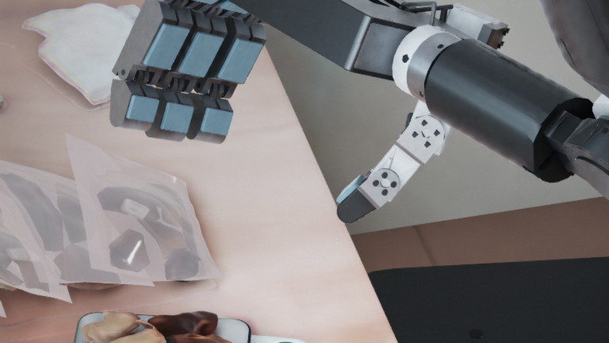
Q1. What's the length of the vector from the filled zip lock bag at (122, 210) to the spot at pixel (80, 330)?
A1. 0.11 meters.

Q2. What depth does the camera see the spot at pixel (591, 91) at?
A2. 2.62 meters.

Q3. In terms of distance to the camera, which is greater: the spot at pixel (80, 330) or the spot at pixel (434, 143)?
A3. The spot at pixel (80, 330).

Q4. How far away does the filled zip lock bag at (122, 210) sit from the point where this was shot?
A4. 1.57 meters.

Q5. I need the depth offset of the spot at pixel (518, 237) relative to the spot at pixel (488, 308), please.
A5. 0.73 meters.

